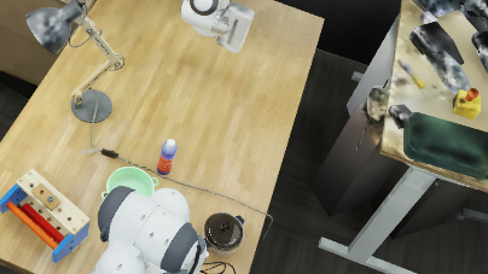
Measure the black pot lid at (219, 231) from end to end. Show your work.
Actual size ≈ 12.1 cm
Endpoints: (204, 231), (242, 231)
Apparent size = 242 − 204 = 38 px
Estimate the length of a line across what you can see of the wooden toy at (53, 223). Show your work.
Actual size ≈ 26.7 cm
Endpoints: (13, 186), (78, 246)
Apparent size = √((78 − 13)² + (246 − 186)²) = 88 px
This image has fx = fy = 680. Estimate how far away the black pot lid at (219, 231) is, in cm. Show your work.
Depth = focal length × actual size ÷ apparent size = 680 × 12.1 ÷ 38 = 216.5 cm
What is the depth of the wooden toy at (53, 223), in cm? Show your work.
Depth = focal length × actual size ÷ apparent size = 680 × 26.7 ÷ 88 = 206.3 cm
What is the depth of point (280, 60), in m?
2.724
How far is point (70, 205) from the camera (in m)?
2.032
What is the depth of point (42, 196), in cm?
202.9
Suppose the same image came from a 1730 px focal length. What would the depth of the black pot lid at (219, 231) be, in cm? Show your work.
Depth = focal length × actual size ÷ apparent size = 1730 × 12.1 ÷ 38 = 550.9 cm
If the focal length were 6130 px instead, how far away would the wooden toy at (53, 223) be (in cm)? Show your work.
Depth = focal length × actual size ÷ apparent size = 6130 × 26.7 ÷ 88 = 1859.9 cm
